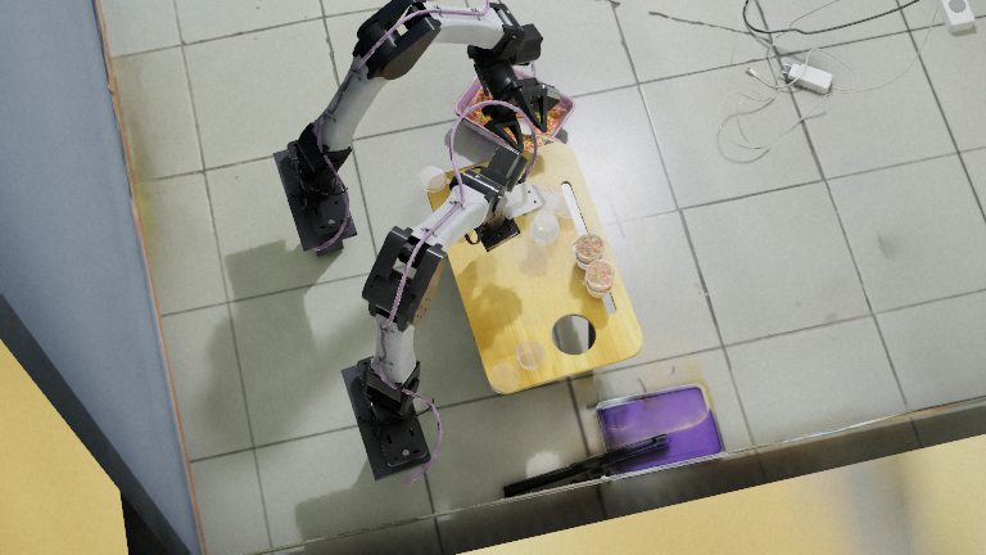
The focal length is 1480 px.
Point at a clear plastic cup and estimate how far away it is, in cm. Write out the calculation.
Pixel: (527, 356)
Edges: (491, 390), (540, 344)
Apparent span = √((540 - 491)² + (390 - 344)²) = 67 px
Actual span ≈ 12.0 cm
Distance = focal length × actual span / apparent span = 1480 × 12.0 / 67 = 265.1 cm
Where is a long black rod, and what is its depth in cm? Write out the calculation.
Pixel: (555, 475)
Edges: (504, 496), (670, 443)
Apparent span = √((670 - 504)² + (496 - 443)²) = 174 px
Actual span ≈ 32.4 cm
Distance = focal length × actual span / apparent span = 1480 × 32.4 / 174 = 275.6 cm
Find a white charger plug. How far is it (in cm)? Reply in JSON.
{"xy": [822, 77], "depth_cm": 308.8}
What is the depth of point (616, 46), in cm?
314.0
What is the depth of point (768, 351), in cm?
287.2
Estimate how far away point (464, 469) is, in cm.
276.5
